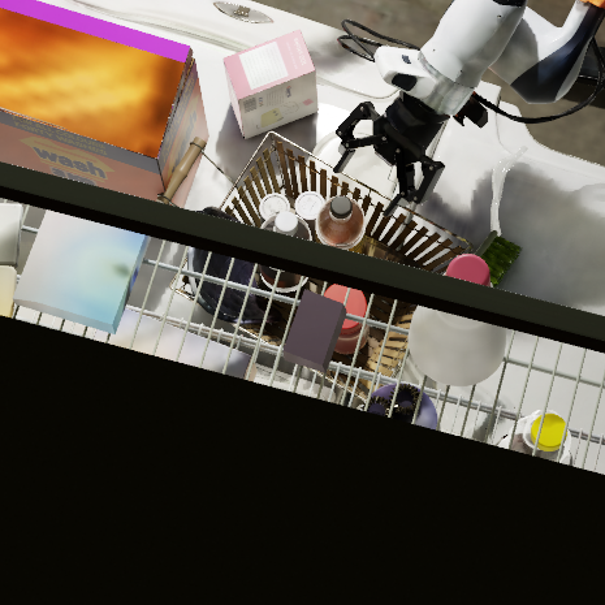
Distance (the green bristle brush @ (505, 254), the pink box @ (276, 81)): 1.3 feet
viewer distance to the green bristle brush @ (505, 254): 9.6 feet
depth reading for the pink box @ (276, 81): 9.5 feet
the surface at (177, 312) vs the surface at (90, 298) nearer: the surface at (90, 298)
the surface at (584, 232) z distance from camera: 9.7 feet
